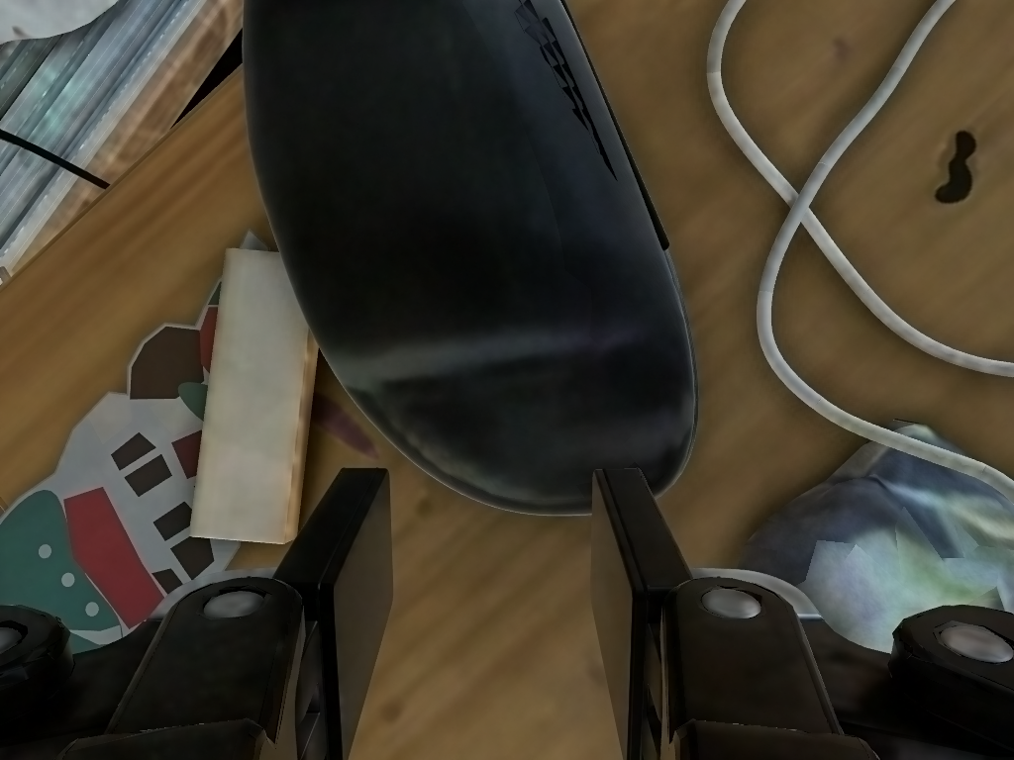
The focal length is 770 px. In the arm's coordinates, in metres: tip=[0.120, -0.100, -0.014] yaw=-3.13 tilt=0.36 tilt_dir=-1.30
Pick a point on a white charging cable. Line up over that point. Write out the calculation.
White charging cable: pixel (829, 158)
Going straight down, the gripper lands at: (520, 512)
Error right in the image: about 0.079 m
Error up in the image: about 0.089 m
Image right, in the arm's axes = (cos(yaw), sin(yaw)) = (cos(-3.13), sin(-3.13)) = (-1.000, -0.012)
Image up, in the arm's axes = (-sin(yaw), cos(yaw)) = (0.012, -1.000)
Move = error right * image right + error up * image up = 0.079 * (-1.000, -0.012) + 0.089 * (0.012, -1.000) = (-0.078, -0.090) m
Target = tip + move = (0.120, -0.100) + (-0.078, -0.090) = (0.042, -0.190) m
Distance to move = sqrt((-0.078)^2 + (-0.090)^2) = 0.119 m
Already lined up (within 0.02 m)? 0.119 >= 0.02, so no
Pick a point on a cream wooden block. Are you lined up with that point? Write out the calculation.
Cream wooden block: pixel (270, 469)
Going straight down, the gripper lands at: (520, 512)
Error right in the image: about -0.065 m
Error up in the image: about 0.010 m
Image right, in the arm's axes = (cos(yaw), sin(yaw)) = (cos(-3.13), sin(-3.13)) = (-1.000, -0.012)
Image up, in the arm's axes = (-sin(yaw), cos(yaw)) = (0.012, -1.000)
Move = error right * image right + error up * image up = -0.065 * (-1.000, -0.012) + 0.010 * (0.012, -1.000) = (0.065, -0.009) m
Target = tip + move = (0.120, -0.100) + (0.065, -0.009) = (0.185, -0.109) m
Distance to move = sqrt(0.065^2 + (-0.009)^2) = 0.066 m
Lined up (within 0.02 m)? 0.066 >= 0.02, so no
